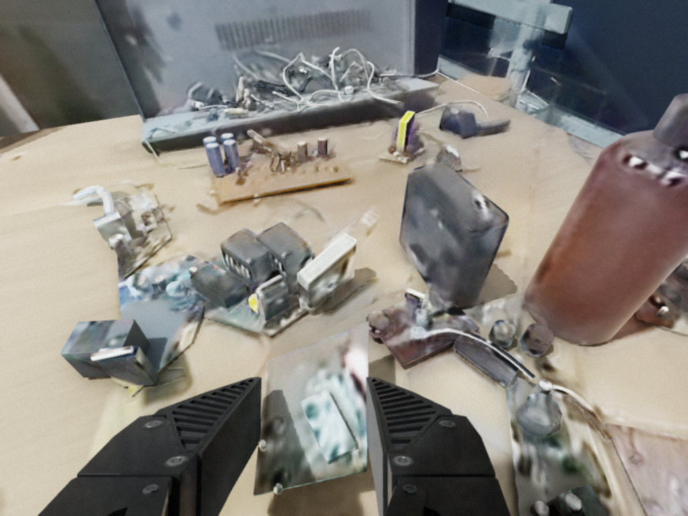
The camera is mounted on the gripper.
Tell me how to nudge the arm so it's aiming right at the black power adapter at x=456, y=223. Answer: Shift 3.3 inches right and 3.6 inches up.
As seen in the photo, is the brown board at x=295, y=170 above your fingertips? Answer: Yes.
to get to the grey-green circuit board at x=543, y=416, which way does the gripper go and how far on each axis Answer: Estimate: 4.6 inches right, 0.6 inches down and 1.1 inches forward.
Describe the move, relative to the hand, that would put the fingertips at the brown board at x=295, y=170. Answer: To get to the brown board at x=295, y=170: 1.6 inches left, 7.0 inches up and 9.1 inches forward.
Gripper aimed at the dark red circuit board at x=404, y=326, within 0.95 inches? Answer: no
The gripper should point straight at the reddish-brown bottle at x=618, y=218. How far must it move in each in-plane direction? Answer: Translate 6.1 inches right and 3.4 inches up.
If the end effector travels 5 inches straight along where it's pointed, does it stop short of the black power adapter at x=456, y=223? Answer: no
